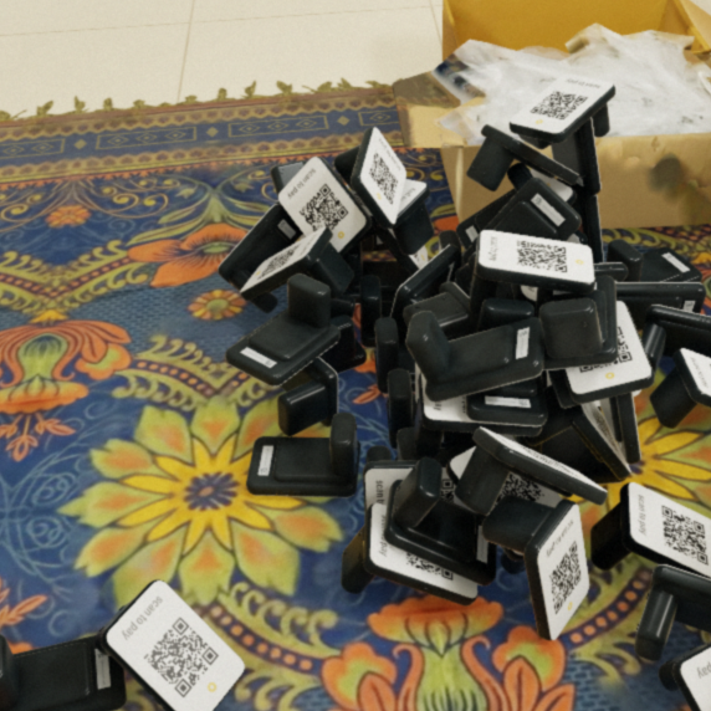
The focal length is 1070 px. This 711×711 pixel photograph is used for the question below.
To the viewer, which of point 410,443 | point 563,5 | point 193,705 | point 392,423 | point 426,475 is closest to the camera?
point 193,705

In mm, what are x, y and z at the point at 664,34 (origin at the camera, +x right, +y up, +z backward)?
(576, 599, -1995)

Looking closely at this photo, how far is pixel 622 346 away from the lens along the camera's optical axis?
131.8 centimetres

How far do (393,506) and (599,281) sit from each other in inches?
15.63

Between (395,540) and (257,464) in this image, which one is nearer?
(395,540)

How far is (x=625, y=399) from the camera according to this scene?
1.310m

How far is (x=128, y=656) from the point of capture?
3.867 ft

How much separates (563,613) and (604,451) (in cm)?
22.3

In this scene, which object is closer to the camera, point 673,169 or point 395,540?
point 395,540

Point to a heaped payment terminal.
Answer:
(697,548)

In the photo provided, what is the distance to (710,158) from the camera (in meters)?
1.817

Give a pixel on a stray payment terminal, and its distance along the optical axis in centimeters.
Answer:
[95, 688], 122.8 centimeters

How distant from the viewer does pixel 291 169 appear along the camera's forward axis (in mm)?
1798

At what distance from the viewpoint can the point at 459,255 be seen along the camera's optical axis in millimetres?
1739

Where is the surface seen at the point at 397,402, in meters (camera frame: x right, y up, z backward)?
(0.057, -0.064, -1.476)

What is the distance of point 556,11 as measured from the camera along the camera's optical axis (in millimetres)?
2281

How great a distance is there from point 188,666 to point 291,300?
0.552 metres

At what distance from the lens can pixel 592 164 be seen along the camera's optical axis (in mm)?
1672

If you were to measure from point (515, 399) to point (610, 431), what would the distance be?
19.9 centimetres
